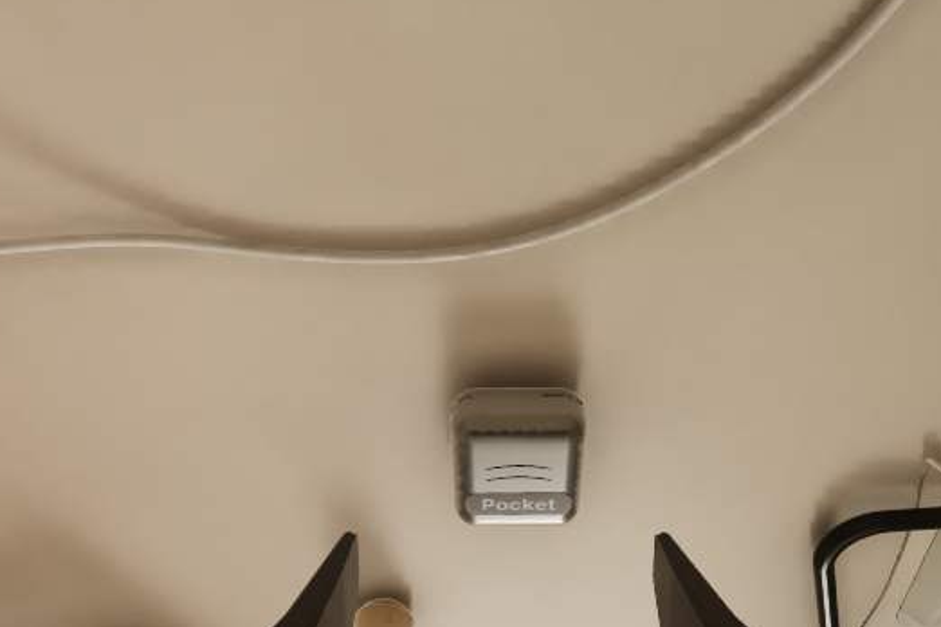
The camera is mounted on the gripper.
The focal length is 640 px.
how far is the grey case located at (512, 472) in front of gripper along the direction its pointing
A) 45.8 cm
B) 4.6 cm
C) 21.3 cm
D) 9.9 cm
B
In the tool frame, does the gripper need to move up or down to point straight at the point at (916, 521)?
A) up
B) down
B
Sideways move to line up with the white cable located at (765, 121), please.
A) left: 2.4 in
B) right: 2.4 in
B
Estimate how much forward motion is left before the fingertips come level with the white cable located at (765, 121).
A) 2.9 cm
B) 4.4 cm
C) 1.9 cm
A
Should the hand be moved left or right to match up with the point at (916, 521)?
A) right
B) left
A
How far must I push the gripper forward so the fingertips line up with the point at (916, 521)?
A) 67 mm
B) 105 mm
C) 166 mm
A
